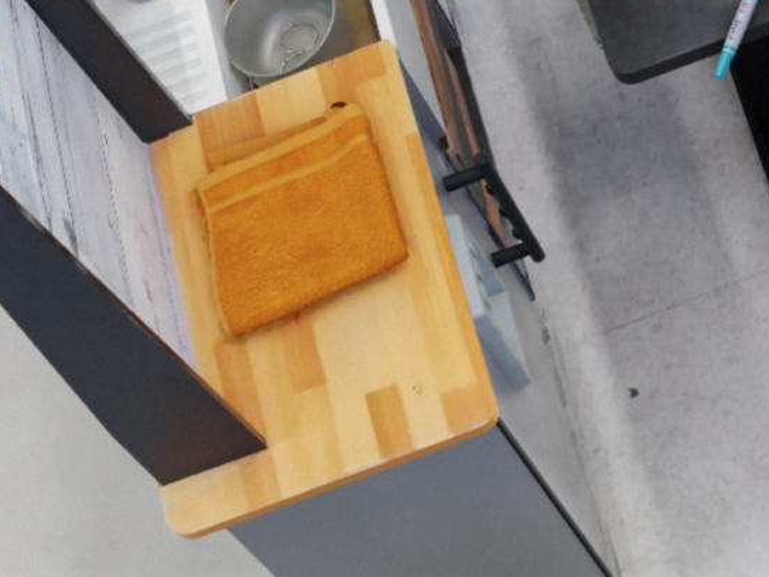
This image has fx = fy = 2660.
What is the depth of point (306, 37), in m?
2.547
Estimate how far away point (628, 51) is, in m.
2.124
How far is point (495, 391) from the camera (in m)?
2.356
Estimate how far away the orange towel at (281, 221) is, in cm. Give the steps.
Actual span ≈ 17.5 cm
Edge pixels: (207, 252), (389, 178)
Span in pixels = sqrt((389 - 207)^2 + (252 - 178)^2) = 196 px
Depth = focal length * actual span / span in pixels = 2660 * 17.5 / 196 = 237.5 cm
